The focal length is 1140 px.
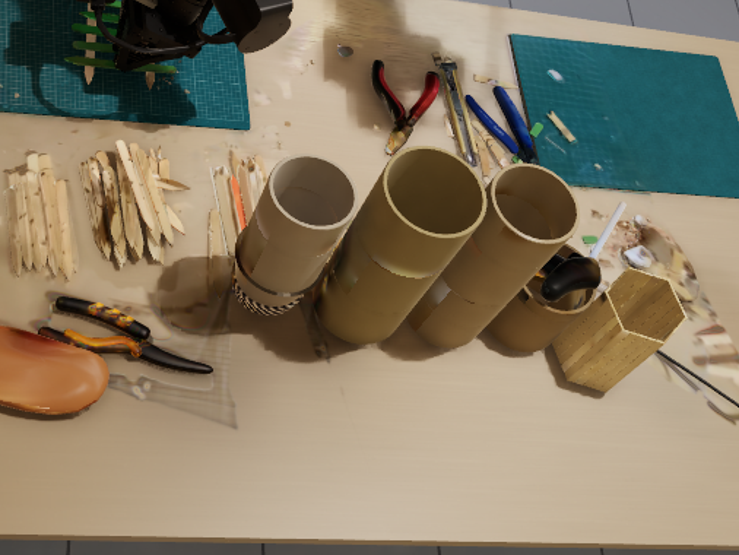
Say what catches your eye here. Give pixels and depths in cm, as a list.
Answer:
- green cutting mat (10, 60): 118.0 cm
- tube (289, 241): 98.9 cm

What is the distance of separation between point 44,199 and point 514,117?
0.556 m

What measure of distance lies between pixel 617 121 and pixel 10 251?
741 millimetres

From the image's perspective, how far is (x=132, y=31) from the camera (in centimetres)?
112.6

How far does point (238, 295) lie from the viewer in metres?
1.108

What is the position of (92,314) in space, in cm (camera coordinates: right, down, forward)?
(-26.0, 3.5, 105.8)

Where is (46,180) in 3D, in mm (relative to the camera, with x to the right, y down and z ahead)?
(-321, -97, 1121)

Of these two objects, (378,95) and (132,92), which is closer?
(132,92)

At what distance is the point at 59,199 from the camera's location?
111.6 cm

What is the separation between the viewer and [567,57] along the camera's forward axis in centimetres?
143.7

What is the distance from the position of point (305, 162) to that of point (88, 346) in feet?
0.863

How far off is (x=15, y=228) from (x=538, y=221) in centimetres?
50.0

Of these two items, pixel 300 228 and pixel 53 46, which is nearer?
pixel 300 228

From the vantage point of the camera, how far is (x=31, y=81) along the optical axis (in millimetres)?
1175

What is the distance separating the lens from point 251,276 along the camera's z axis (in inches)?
41.65

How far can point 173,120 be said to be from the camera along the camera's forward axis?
1.207 meters

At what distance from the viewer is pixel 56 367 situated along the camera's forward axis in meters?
1.008

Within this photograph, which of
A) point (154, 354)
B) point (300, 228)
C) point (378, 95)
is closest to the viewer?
point (300, 228)
